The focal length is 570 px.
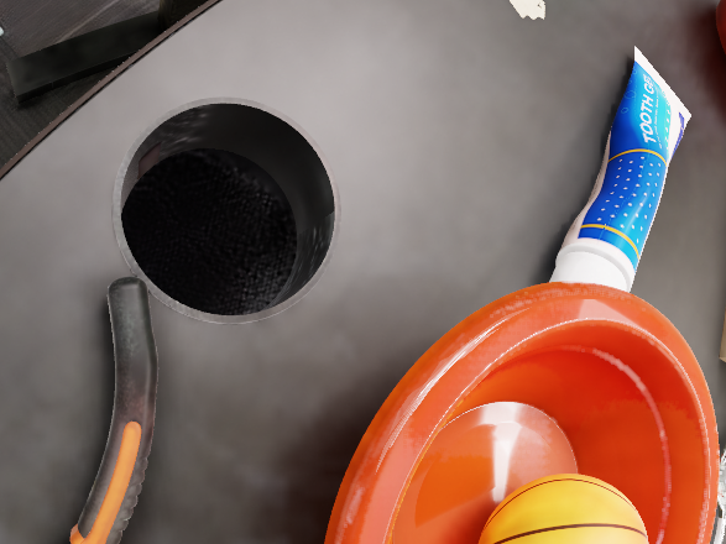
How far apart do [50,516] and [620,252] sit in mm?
220

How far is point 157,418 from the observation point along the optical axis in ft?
0.534

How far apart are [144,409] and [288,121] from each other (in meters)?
0.107

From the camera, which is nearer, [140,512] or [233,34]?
[140,512]

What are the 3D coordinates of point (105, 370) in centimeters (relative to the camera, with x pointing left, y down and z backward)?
(7.8, 3.0, -15.8)

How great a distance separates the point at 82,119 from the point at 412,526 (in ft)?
0.595

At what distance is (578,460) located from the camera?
223 mm

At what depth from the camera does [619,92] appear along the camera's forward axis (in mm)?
269

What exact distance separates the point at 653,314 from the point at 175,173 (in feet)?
0.634

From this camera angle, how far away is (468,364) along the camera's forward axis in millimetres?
146

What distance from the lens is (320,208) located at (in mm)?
212

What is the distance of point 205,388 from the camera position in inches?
6.69

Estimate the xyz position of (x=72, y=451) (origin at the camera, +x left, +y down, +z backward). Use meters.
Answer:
(0.088, 0.055, -0.150)

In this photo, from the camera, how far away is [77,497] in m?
0.149

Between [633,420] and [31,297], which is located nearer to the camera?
[31,297]

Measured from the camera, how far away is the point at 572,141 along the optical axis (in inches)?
9.75

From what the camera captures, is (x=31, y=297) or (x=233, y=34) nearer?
(x=31, y=297)
